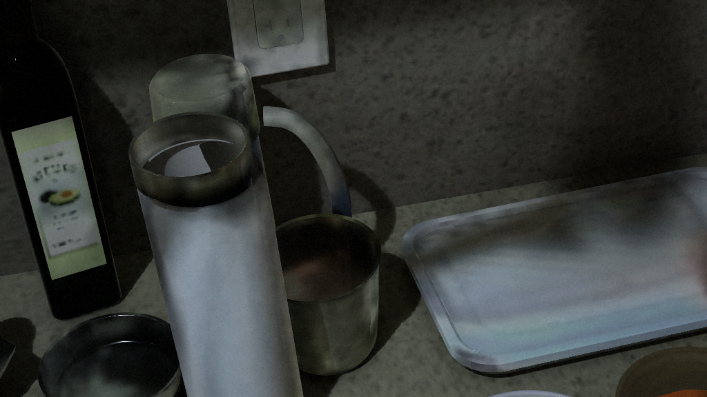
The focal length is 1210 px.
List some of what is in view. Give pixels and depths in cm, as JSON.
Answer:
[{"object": "white cylinder", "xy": [215, 198], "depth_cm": 67.6}, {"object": "dark oil bottle", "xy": [53, 192], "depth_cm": 84.5}, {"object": "white serving tray", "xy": [488, 260], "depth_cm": 90.2}]

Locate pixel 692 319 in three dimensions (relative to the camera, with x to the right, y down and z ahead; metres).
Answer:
(0.234, 0.084, 0.834)

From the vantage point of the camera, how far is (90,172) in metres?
0.851

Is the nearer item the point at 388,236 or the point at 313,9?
the point at 313,9

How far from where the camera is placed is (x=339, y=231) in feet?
2.842

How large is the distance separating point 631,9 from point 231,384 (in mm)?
436

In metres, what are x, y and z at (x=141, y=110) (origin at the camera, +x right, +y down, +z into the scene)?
(-0.158, -0.066, 0.901)

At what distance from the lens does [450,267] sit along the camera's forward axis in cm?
90.3

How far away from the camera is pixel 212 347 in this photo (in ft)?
2.379

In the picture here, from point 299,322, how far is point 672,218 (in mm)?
315

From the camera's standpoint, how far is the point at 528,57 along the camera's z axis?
0.942 meters

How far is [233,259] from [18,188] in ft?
0.735

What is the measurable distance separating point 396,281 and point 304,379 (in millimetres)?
121

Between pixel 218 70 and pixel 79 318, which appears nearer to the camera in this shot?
pixel 218 70

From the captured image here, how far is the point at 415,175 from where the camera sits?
98.4 centimetres

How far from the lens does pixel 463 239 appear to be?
3.048 ft

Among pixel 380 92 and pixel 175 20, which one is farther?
pixel 380 92

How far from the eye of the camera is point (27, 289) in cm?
94.4
